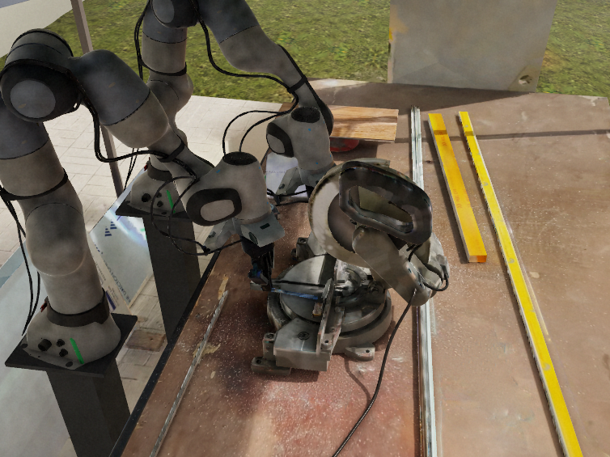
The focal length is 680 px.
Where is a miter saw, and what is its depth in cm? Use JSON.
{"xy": [373, 208], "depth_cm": 150.5}
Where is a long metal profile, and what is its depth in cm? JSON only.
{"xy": [425, 416], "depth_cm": 146.6}
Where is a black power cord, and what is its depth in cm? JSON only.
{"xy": [405, 310], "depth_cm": 150.3}
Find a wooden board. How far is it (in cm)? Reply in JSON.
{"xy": [344, 121], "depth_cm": 238.0}
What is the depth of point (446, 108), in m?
2.68
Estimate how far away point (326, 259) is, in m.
1.76
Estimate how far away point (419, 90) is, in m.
2.81
